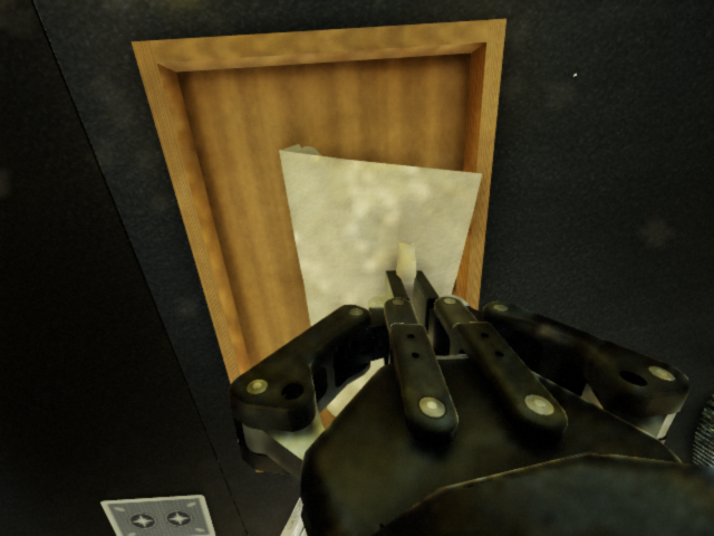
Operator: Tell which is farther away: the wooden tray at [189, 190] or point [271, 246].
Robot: Point [271, 246]
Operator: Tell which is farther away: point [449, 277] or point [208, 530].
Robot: Point [208, 530]
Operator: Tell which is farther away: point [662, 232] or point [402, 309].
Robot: Point [662, 232]
